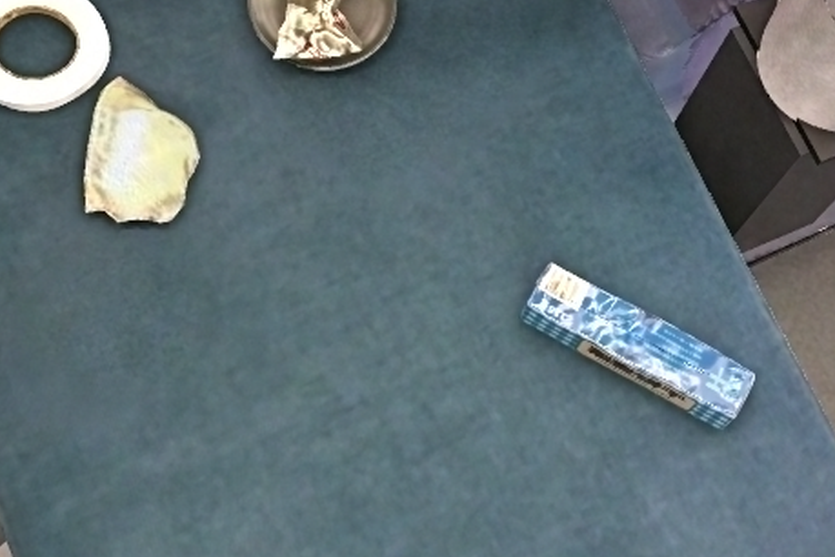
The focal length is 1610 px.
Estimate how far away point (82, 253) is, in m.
1.392
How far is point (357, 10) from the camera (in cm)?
148.7
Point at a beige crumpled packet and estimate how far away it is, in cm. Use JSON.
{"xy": [119, 181], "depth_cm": 138.8}
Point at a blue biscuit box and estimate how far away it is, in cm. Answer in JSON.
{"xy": [579, 326], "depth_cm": 136.7}
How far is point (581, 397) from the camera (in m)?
1.398
